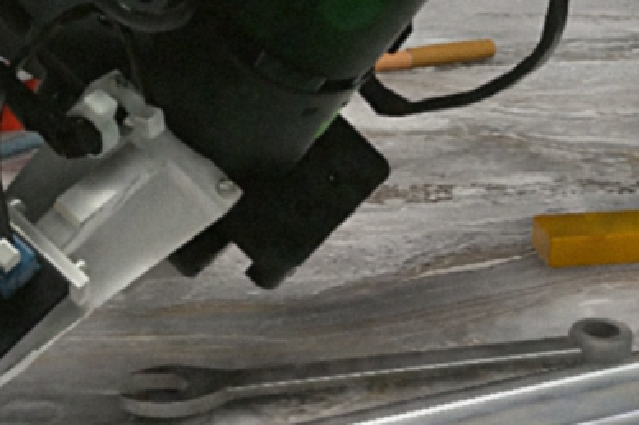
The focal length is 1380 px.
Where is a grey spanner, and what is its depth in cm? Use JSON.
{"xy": [285, 378], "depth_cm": 45.7}
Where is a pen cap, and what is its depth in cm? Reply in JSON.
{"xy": [421, 53], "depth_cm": 84.1}
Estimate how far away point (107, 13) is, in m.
0.368
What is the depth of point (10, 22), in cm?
56.9
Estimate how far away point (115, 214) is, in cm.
38.8
